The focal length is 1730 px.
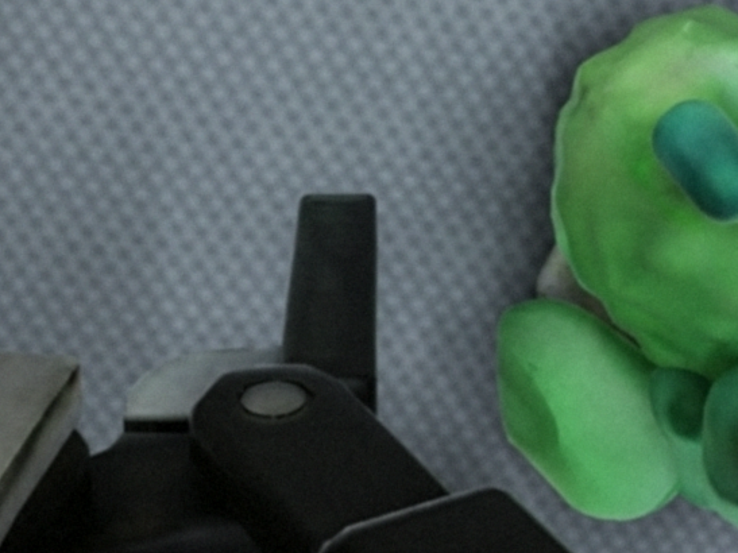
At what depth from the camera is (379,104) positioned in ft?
0.674

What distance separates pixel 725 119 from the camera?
16.7 centimetres

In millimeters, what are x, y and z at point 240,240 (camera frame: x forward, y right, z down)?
(209, -15, -4)

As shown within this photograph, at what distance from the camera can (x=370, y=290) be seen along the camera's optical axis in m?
0.143

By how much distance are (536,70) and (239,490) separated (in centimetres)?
10.3

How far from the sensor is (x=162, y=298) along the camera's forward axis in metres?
0.211

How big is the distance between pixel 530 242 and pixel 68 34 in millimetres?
61

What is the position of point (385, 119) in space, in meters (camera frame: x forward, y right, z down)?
(0.206, 0.002, -0.019)

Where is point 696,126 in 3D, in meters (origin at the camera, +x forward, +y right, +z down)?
(0.166, 0.032, -0.014)

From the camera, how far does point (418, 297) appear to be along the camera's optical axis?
0.212 m

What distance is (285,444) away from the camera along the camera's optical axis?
0.116 meters

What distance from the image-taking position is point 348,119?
20.6 centimetres

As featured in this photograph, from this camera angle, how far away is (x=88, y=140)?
206 mm

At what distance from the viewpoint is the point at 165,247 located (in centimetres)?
20.9

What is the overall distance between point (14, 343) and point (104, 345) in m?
0.011
